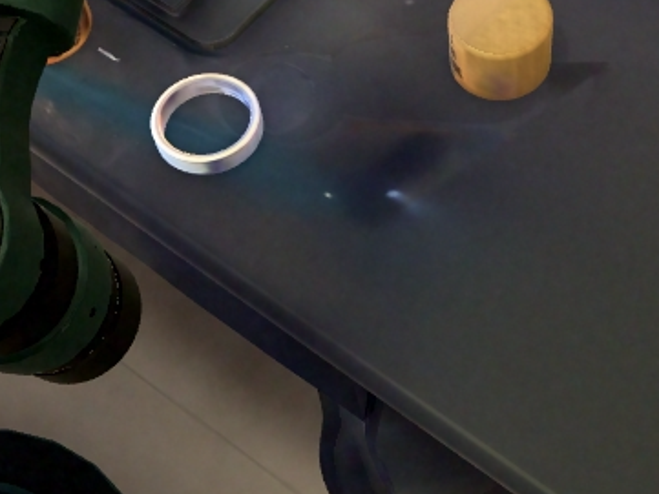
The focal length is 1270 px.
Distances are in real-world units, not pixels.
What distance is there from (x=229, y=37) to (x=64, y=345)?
582 millimetres

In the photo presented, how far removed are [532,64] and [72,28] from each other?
56.1 centimetres

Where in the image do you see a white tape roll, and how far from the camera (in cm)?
(165,104), 109.4 cm

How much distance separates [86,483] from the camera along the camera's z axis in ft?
5.066

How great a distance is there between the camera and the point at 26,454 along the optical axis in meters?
1.572

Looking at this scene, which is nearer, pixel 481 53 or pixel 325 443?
pixel 481 53

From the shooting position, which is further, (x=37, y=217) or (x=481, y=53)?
(x=481, y=53)

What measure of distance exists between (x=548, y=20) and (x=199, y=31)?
30.8cm

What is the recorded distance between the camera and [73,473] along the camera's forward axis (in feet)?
5.095

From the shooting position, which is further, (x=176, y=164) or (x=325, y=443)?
(x=325, y=443)

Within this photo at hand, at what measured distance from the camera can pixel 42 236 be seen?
1.816 feet

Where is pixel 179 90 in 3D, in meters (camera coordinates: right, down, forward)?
(-0.128, -0.135, 1.100)

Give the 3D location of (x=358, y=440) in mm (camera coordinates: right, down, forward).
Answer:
(28, 184, 1210)

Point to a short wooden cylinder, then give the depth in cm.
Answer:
(517, 59), 103.2 cm

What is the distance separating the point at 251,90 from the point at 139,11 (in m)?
0.148

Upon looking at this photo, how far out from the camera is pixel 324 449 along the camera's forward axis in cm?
129.1

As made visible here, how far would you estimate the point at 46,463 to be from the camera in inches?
61.54

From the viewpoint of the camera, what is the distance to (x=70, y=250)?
58.1 cm

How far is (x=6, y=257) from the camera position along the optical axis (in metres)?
0.521
